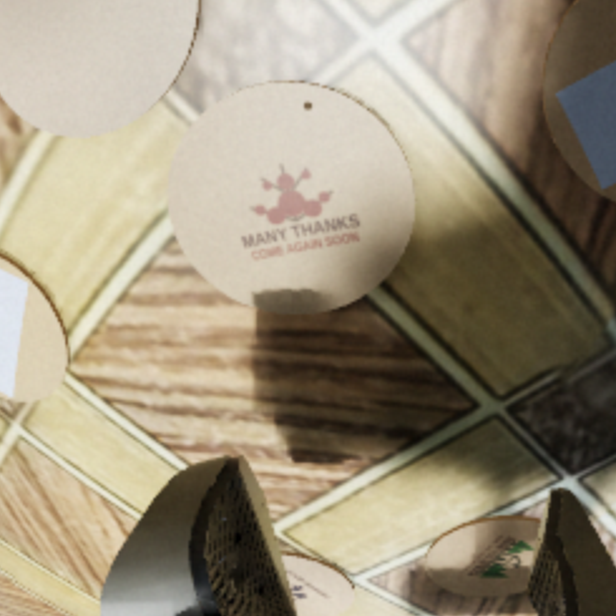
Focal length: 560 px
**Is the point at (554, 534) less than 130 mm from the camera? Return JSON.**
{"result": true}

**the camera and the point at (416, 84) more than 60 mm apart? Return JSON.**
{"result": true}

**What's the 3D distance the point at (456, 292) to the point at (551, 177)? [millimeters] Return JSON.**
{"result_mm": 35}

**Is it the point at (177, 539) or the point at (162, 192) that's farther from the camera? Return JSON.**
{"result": "point at (162, 192)"}

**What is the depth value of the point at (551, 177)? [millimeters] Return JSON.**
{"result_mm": 107}

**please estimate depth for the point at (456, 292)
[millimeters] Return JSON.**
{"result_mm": 125}

